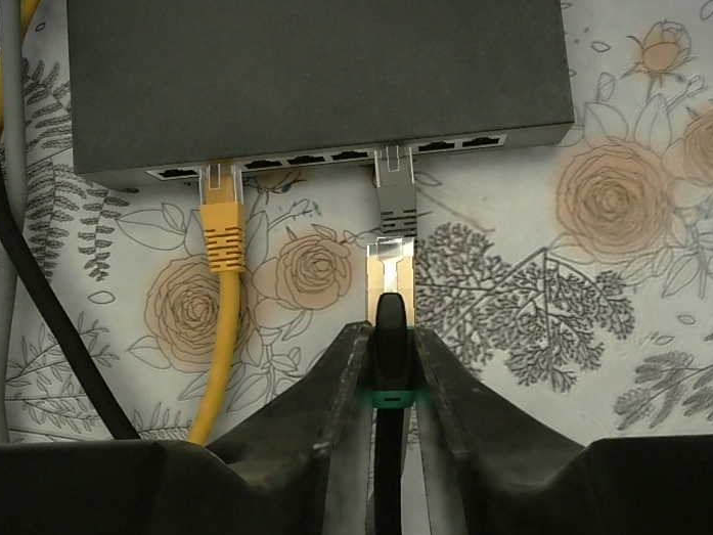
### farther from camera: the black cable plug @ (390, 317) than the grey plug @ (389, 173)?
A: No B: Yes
A

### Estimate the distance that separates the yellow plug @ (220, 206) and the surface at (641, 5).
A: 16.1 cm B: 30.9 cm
A

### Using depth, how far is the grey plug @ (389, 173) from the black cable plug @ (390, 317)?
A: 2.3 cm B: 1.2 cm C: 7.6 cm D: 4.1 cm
C

